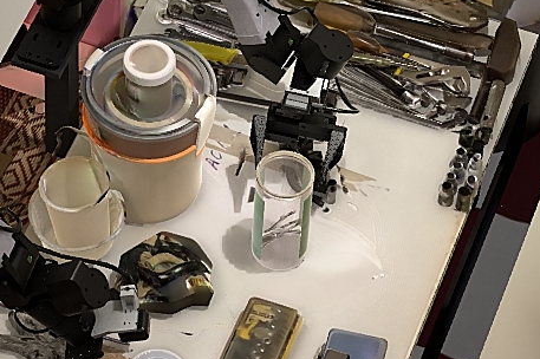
Q: Please report the distance between the lens and the clear plastic jar near (275,221). Use a full sentence.
A: Looking through the camera, the clear plastic jar near (275,221) is about 4.07 meters away.
Q: What would you say the width of the clear plastic jar near (275,221) is? Use a full sentence.
A: For the clear plastic jar near (275,221), the width is 0.08 meters.
Q: Where along the depth axis is the large cream cylinder near (174,163), counting from the camera? Use a full sentence.
A: From the look of it, the large cream cylinder near (174,163) is 4.09 meters from the camera.
